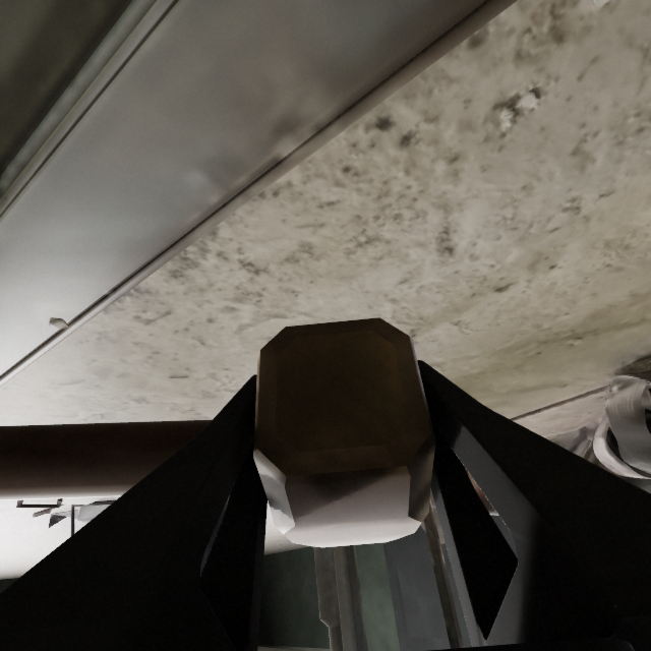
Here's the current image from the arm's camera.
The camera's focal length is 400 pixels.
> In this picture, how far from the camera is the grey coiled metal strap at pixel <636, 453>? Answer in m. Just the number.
1.095
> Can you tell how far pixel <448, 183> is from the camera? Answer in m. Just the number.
0.384
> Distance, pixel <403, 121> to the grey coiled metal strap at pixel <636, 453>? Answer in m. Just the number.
1.221
